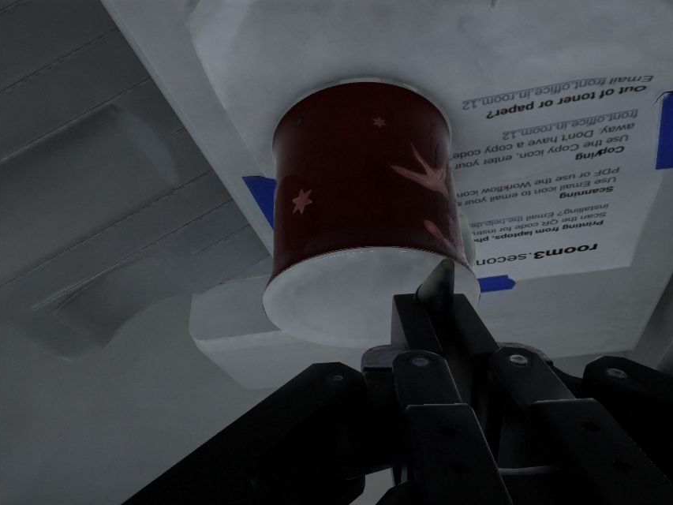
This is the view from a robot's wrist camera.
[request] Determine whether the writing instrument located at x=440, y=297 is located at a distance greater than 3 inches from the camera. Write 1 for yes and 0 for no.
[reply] 1
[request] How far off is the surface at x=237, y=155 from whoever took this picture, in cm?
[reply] 30.3 centimetres
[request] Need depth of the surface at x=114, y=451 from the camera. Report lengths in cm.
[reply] 84.6 centimetres
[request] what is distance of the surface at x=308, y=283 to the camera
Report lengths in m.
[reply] 0.231 metres
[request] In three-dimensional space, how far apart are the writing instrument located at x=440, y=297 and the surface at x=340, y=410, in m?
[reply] 0.051 metres
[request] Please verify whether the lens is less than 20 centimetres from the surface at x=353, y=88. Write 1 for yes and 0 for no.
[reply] 0
